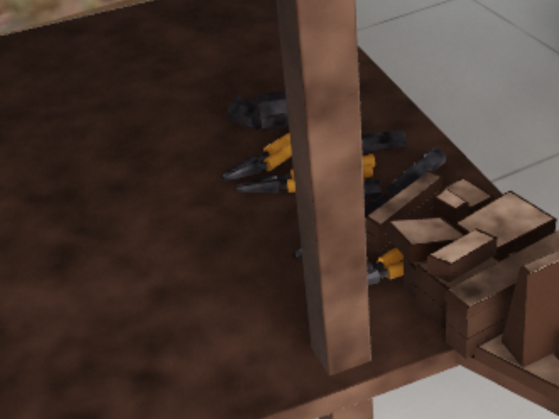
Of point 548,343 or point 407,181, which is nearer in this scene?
point 548,343

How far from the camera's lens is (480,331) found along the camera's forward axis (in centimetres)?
100.4

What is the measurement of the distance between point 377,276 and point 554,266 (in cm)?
24.8

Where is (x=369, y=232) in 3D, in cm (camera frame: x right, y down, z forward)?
(10.6, 2.7, 114.2)

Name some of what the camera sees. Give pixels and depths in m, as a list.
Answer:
- brown wood offcut [536,310]: 0.935 m
- yellow handled pliers [271,161]: 1.310 m

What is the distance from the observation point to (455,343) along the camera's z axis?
3.348 ft

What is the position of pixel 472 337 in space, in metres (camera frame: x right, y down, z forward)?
(0.201, 0.132, 0.999)

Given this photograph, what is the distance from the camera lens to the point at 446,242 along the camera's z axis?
3.487 feet

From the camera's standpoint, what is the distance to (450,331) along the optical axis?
1.02m

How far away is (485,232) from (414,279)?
3.73 inches

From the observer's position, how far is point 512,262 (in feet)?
3.33

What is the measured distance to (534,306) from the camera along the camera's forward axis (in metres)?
0.93

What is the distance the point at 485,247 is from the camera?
1032 mm

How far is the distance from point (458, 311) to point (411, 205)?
0.667 feet

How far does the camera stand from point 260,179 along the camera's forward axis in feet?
4.19

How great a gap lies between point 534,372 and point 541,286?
101 millimetres
